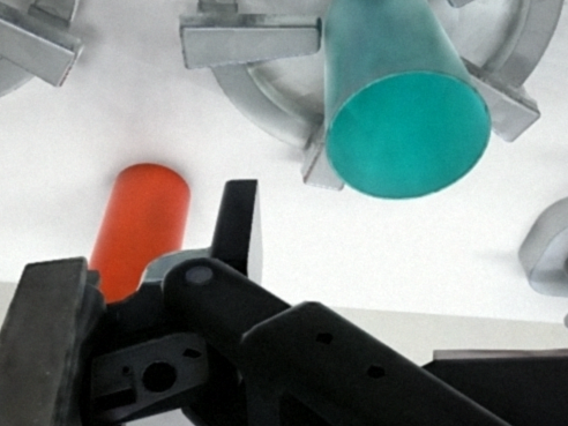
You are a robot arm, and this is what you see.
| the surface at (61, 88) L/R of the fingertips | left |
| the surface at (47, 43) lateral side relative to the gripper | left |
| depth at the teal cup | 248 mm |
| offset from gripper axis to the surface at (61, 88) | 127 mm to the left, 11 mm down |
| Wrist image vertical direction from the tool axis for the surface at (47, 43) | up |
